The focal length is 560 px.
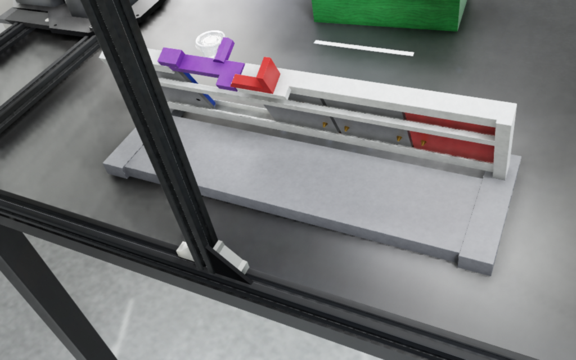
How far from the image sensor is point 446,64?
0.736 m

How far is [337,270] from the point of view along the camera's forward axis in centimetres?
53.2

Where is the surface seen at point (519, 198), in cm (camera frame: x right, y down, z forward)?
(23.2, 1.9, 56.2)

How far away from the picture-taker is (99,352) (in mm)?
1161

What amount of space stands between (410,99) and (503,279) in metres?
0.182

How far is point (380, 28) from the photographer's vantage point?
2.693ft

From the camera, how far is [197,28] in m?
0.898

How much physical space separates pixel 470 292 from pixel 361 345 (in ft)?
0.353

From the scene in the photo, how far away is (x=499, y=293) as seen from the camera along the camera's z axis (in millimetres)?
491

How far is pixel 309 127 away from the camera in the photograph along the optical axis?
0.618m

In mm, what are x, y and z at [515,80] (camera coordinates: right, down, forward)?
(282, -124, 694)

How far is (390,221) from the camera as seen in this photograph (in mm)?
540

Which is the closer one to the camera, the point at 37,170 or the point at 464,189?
the point at 464,189

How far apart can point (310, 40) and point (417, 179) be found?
1.119 feet

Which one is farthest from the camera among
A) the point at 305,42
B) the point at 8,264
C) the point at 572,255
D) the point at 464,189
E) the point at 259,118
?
the point at 8,264

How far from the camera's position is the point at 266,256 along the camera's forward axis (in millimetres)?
556

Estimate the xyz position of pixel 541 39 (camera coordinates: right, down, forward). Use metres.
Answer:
(0.338, -0.187, 0.746)

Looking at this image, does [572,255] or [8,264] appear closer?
[572,255]

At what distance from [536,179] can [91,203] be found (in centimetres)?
48.8

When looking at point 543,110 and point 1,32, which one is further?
point 1,32

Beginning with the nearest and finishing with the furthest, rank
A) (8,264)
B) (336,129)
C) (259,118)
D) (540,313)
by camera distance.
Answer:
(540,313) → (336,129) → (259,118) → (8,264)

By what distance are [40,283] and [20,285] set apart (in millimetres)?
32

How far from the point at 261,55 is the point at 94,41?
276 millimetres
